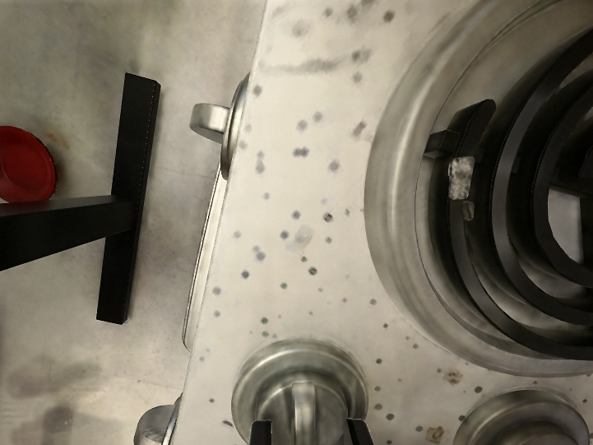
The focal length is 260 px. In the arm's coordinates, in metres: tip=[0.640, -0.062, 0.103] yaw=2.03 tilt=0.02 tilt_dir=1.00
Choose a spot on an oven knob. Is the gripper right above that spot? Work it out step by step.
Oven knob: pixel (157, 433)
Where the gripper would land: (305, 429)
Offset right in the image: about -0.082 m
Offset up in the image: about -0.061 m
Image right, in the arm's axes = (cos(yaw), sin(yaw)) = (cos(2.03), sin(2.03)) = (-0.443, 0.896)
Image up, in the arm's axes = (-sin(yaw), cos(yaw)) = (-0.896, -0.443)
Move = offset right * image right + offset up * image up = -0.082 * (-0.443, 0.896) + (-0.061) * (-0.896, -0.443) = (0.091, -0.046) m
New position = tip + move = (0.640, -0.062) + (0.091, -0.046) = (0.731, -0.108) m
Distance to move = sqrt(0.091^2 + (-0.046)^2) = 0.102 m
Lined up (within 0.02 m)? 0.102 >= 0.02, so no
